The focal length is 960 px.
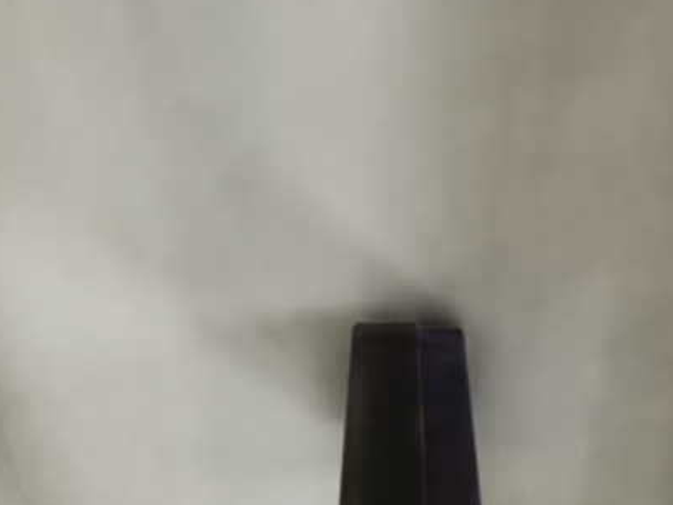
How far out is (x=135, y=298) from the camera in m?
0.108

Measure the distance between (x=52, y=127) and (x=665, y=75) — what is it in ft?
0.194

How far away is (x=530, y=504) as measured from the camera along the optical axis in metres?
0.112

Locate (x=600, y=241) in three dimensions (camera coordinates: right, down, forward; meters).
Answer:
(0.025, -0.001, 0.091)

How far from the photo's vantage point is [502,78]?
0.084 m

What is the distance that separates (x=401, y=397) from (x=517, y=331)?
17 mm

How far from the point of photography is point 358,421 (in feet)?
0.282

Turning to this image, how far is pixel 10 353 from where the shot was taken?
0.117 meters

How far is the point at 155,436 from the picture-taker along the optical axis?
0.120 m

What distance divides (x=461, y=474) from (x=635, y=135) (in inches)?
1.32

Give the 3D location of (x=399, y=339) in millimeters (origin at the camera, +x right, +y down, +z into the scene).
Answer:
(6, 9, 95)

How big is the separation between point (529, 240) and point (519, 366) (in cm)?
1.6

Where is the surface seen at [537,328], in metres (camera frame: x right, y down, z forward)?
(0.021, 0.008, 0.098)

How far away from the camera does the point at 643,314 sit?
0.094 metres

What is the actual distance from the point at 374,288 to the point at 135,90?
31 millimetres

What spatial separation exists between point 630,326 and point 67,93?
6.1cm

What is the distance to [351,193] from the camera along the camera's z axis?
94 millimetres

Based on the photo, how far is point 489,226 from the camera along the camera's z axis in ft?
0.304
